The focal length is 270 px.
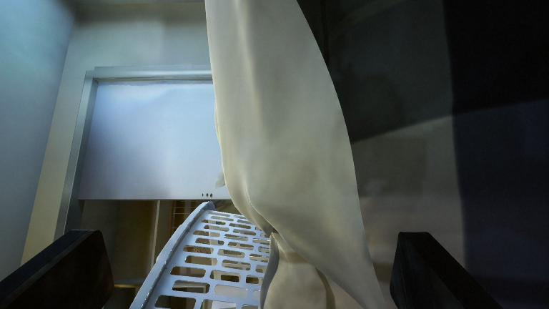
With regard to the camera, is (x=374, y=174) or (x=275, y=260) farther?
(x=275, y=260)

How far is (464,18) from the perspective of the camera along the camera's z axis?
0.444 ft

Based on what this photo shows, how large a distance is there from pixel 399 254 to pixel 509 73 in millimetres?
111

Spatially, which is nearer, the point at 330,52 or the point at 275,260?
the point at 330,52

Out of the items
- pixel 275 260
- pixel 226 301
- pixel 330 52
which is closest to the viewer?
pixel 330 52

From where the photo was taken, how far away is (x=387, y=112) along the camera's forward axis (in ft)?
0.493

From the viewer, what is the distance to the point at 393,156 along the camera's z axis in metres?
0.145

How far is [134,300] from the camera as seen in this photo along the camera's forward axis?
41.5 centimetres

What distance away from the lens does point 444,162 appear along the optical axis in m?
0.128

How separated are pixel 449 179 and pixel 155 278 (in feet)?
1.539

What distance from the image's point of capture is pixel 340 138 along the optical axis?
0.079 metres

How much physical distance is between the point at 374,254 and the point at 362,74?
99 millimetres

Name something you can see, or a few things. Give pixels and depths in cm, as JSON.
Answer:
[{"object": "white basket", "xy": [169, 260], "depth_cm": 52.8}, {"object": "cream pillow", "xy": [292, 114], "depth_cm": 10.5}]

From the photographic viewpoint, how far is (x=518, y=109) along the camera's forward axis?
0.118 meters

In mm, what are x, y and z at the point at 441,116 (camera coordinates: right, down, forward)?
(83, -19, 135)

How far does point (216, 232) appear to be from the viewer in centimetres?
64.6

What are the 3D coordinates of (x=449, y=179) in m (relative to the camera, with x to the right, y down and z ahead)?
(0.081, 0.012, 0.125)

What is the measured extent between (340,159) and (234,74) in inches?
4.34
